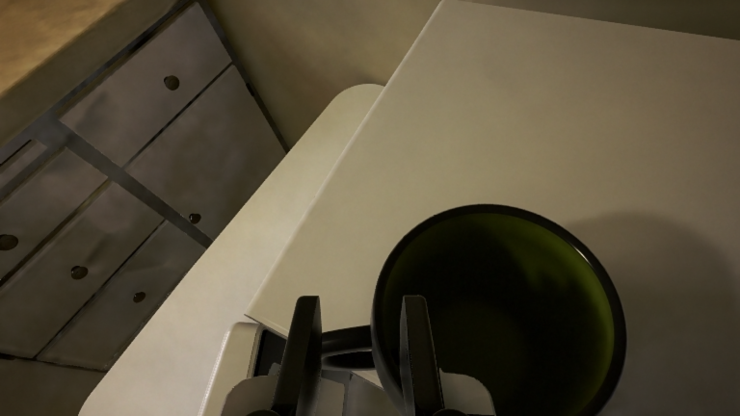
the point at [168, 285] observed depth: 1150 millimeters
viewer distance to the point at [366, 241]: 278 millimeters
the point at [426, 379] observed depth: 92 millimeters
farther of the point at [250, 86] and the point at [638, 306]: the point at [250, 86]
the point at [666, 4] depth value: 419 millimeters
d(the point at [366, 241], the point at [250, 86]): 937 millimeters
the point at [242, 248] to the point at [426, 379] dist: 601 millimeters
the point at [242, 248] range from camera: 647 millimeters
